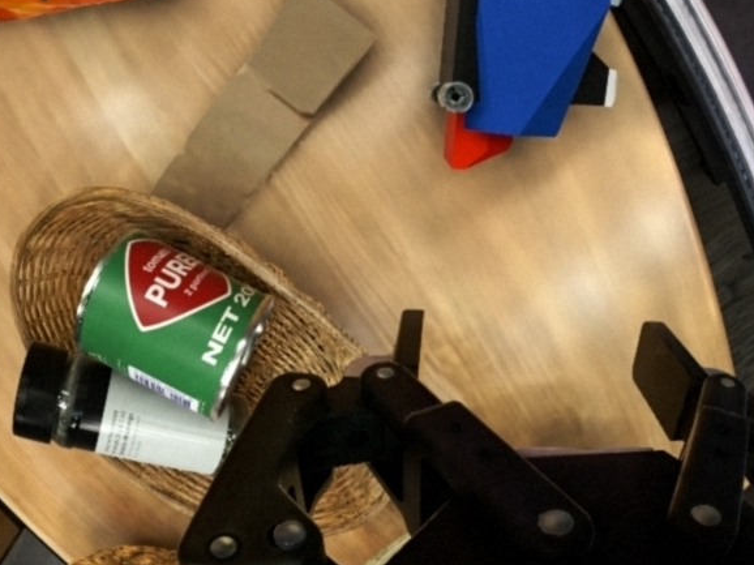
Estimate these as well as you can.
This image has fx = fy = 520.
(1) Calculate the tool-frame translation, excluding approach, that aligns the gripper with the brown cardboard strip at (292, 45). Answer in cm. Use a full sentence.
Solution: In the gripper's frame, pointing the fingers straight at the brown cardboard strip at (292, 45) calls for a shift of 9.4 centimeters left and 10.1 centimeters up.
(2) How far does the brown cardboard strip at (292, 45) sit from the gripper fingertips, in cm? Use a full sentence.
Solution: The distance from the fingertips to the brown cardboard strip at (292, 45) is 15.9 centimeters.
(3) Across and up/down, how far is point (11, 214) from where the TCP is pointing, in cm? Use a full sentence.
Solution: In the wrist camera view, aligning the jaws with point (11, 214) takes a move of 28.9 centimeters left and 3.9 centimeters up.
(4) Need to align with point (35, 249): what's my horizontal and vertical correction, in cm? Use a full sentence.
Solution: For the TCP to aim directly at point (35, 249), the required in-plane correction is 22.5 centimeters left and 2.6 centimeters up.
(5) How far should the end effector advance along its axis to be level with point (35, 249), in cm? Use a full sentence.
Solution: Counting only the direction the gripper points, point (35, 249) is ahead of the jaw tips by 4.0 centimeters.
